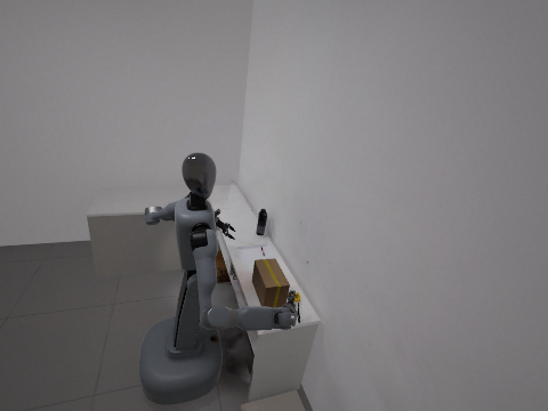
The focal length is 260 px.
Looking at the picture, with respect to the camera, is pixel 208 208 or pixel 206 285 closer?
pixel 206 285

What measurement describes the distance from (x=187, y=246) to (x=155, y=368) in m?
0.93

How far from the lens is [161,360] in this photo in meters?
1.68

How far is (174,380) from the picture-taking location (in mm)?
1595

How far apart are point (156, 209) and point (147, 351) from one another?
97.0 cm

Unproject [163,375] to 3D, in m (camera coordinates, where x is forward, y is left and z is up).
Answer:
(1.607, 0.693, -1.071)

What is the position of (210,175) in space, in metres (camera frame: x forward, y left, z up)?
(1.285, 0.314, 0.150)

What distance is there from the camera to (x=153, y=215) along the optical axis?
163.6 cm

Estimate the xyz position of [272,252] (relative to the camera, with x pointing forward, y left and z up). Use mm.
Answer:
(2191, 15, -393)

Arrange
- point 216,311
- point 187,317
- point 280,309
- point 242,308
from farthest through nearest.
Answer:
point 187,317
point 280,309
point 242,308
point 216,311

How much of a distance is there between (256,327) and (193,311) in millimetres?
591

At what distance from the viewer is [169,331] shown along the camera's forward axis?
1794mm

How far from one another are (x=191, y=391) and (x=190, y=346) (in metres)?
0.25

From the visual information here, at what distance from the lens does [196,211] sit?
1.32 meters

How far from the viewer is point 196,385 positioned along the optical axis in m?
1.63

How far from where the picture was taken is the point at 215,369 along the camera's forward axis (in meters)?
1.73

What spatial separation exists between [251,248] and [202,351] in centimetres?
83.0

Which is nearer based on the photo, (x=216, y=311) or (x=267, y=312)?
(x=216, y=311)

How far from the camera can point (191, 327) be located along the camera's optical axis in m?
1.63

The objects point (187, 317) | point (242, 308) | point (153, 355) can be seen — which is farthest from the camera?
point (153, 355)

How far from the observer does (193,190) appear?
4.252 feet

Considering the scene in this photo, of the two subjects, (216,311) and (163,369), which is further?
(163,369)

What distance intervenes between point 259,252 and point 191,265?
31.55 inches
